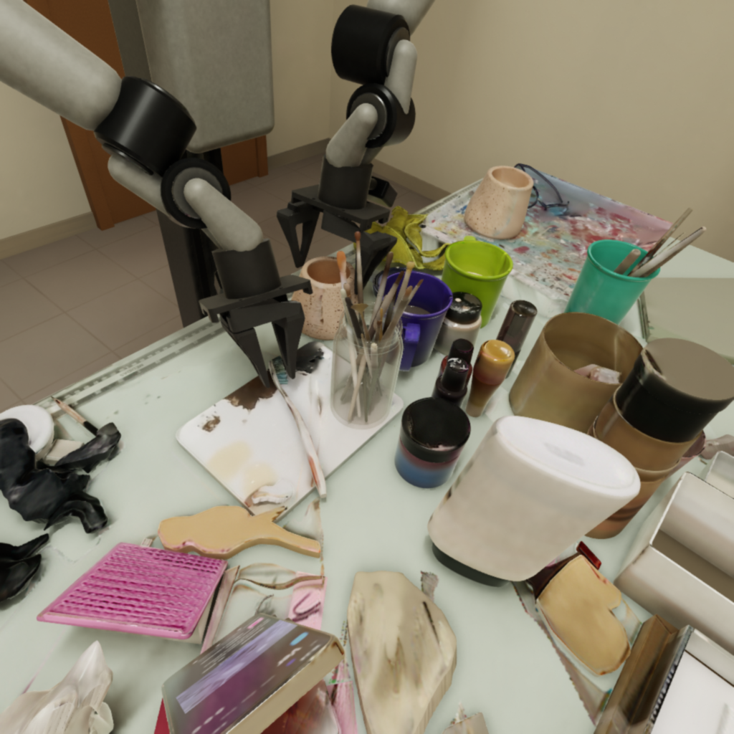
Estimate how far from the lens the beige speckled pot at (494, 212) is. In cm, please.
~80.2 centimetres
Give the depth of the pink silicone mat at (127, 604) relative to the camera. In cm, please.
~34.0 centimetres
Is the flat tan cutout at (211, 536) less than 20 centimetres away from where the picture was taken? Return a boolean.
false
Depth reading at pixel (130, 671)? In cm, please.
~36.0 centimetres
